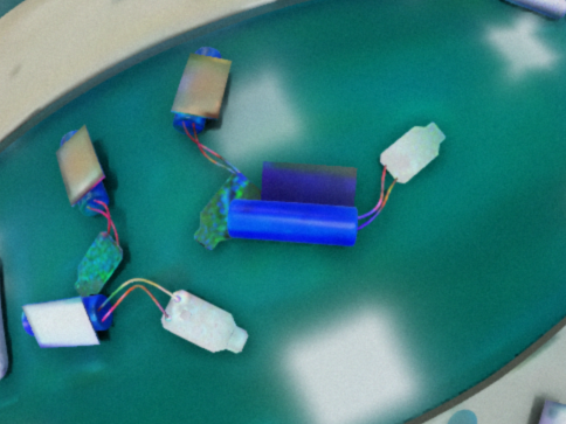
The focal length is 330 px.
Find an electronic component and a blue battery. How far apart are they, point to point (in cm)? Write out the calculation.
Electronic component: at (109, 255), depth ≈ 14.9 cm
Blue battery: at (331, 192), depth ≈ 15.9 cm
Gap across the image ≈ 11.8 cm
Depth gap = 15.9 - 14.9 = 1.0 cm
Distance = √(gap across the image² + depth gap²) = √(11.8² + 1.0²) = 11.8 cm
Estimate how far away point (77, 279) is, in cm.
15.1
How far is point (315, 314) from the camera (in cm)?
15.5
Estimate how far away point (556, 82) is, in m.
0.197
